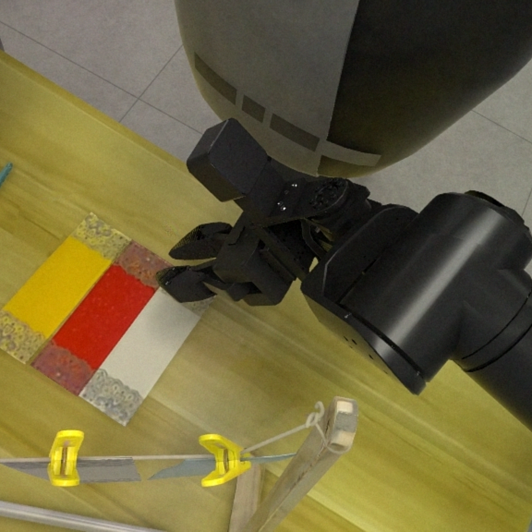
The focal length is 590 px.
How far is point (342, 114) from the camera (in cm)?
45.9
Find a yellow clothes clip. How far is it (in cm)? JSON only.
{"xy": [62, 446], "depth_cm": 30.9}
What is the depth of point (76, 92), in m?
1.73
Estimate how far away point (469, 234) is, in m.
0.36
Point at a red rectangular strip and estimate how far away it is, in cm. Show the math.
Location: (108, 323)
Edge pixels: (53, 380), (151, 251)
Apparent size = sqrt((151 - 53)^2 + (380 - 251)^2) = 162 px
Physical size: about 20.6 cm
Distance = focal length * physical size / apparent size = 590 * 20.6 / 162 = 75.0 cm
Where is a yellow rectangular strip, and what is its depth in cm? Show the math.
Location: (61, 277)
Edge pixels: (1, 349), (110, 226)
Apparent size = sqrt((110 - 1)^2 + (349 - 226)^2) = 164 px
Physical size: about 20.7 cm
Distance = focal length * physical size / apparent size = 590 * 20.7 / 164 = 74.5 cm
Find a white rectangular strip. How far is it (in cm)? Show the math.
Location: (157, 344)
Edge pixels: (126, 330), (170, 361)
Apparent size = sqrt((170 - 126)^2 + (361 - 330)^2) = 54 px
Physical size: about 6.9 cm
Distance = focal length * physical size / apparent size = 590 * 6.9 / 54 = 75.4 cm
